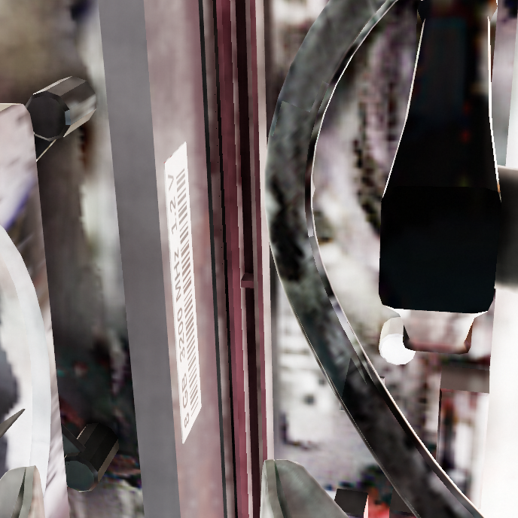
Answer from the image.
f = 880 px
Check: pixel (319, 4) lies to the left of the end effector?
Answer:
no
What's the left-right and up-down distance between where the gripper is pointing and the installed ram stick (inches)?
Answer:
The offset is 0.2 in to the right and 0.3 in up.
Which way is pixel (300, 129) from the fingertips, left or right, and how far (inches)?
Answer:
It's 0.9 in to the right.
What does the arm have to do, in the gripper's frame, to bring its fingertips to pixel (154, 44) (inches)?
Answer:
Pixel (154, 44) is 0.1 in to the right, 1.6 in up and 1.8 in forward.
